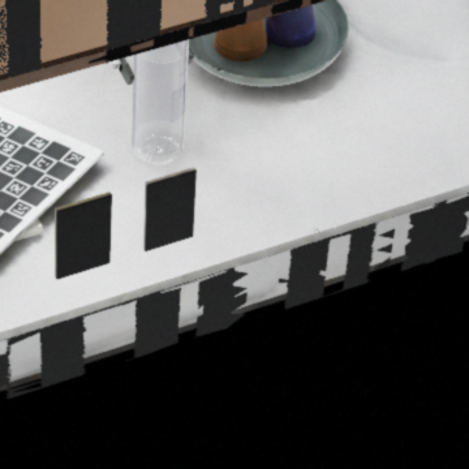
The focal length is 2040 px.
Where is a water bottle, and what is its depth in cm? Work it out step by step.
Pixel: (150, 130)
Edge pixels: (133, 101), (186, 103)
Apparent size = sqrt((186 - 133)^2 + (103 - 101)^2) = 53 px
True size ≈ 7.1 cm
Distance from the camera = focal length * true size / apparent size = 2040 * 7.1 / 53 = 273.3 cm
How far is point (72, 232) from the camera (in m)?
2.355
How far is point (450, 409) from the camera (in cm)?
328.9
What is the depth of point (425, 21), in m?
3.007
